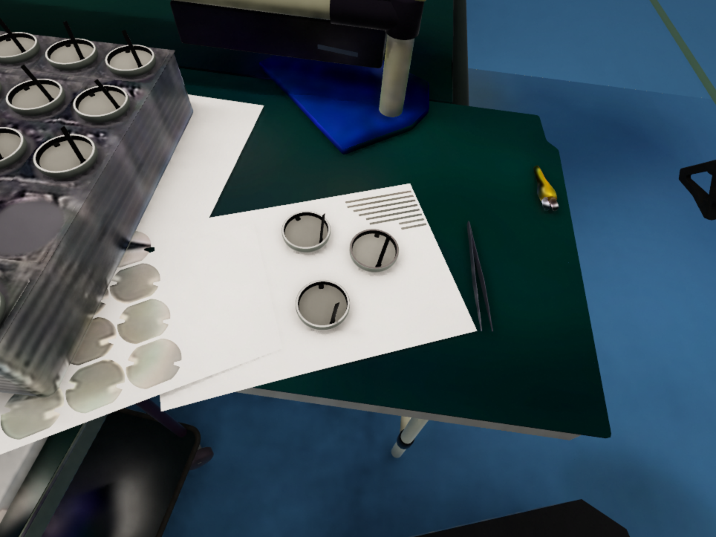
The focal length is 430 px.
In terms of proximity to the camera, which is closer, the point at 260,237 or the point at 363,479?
the point at 260,237

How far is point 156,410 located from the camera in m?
0.804

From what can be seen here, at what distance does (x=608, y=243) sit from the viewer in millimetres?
1485

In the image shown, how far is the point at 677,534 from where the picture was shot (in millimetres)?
1013

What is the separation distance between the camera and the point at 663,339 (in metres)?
1.293

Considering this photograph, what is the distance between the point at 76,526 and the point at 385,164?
3.110 feet

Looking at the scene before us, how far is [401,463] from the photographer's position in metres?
1.064

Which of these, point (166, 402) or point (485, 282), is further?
point (485, 282)

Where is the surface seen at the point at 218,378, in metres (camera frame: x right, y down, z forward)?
(-0.113, 0.089, 0.349)

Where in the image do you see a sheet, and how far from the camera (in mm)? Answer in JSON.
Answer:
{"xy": [197, 288], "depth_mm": 390}

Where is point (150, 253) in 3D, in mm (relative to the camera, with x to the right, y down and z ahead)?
(-197, -14, 408)

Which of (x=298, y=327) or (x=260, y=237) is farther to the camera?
(x=260, y=237)

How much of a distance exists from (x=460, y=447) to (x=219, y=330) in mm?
910

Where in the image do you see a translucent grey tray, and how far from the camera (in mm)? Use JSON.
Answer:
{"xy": [146, 142], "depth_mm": 425}

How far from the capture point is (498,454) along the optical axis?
1088mm

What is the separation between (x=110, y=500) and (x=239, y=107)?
85.3 cm

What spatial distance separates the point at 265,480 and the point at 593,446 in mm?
837

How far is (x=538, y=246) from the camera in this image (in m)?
0.443

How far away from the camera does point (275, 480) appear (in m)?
1.029
